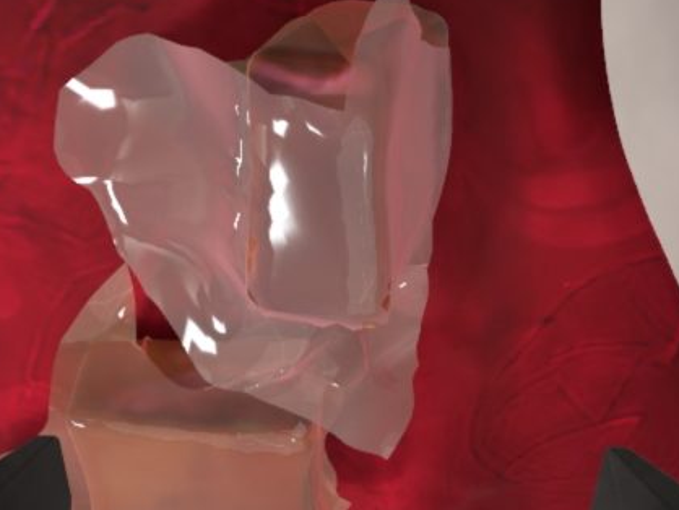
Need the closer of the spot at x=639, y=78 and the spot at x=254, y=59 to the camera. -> the spot at x=254, y=59
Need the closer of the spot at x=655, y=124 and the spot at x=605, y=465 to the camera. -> the spot at x=605, y=465
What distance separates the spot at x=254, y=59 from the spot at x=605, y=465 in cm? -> 9.2 cm
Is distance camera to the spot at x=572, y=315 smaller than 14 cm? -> no
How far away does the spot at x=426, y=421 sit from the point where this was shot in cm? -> 25.5 cm
